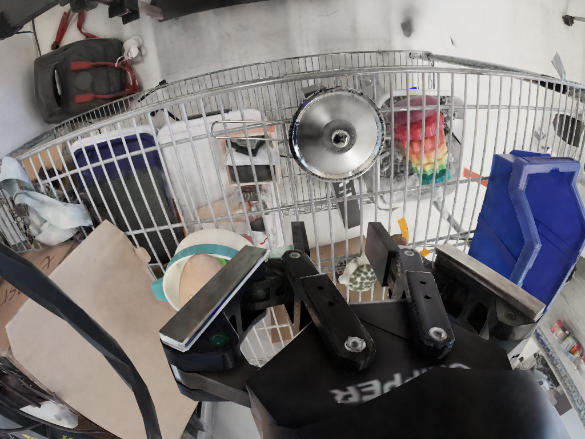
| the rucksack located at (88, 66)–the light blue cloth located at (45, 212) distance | 73.1 cm |
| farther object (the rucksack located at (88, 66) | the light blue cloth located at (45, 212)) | the rucksack |
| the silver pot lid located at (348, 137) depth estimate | 26.3 cm |
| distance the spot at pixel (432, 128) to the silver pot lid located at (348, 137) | 50.8 cm |
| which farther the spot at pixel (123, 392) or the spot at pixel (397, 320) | the spot at pixel (123, 392) |
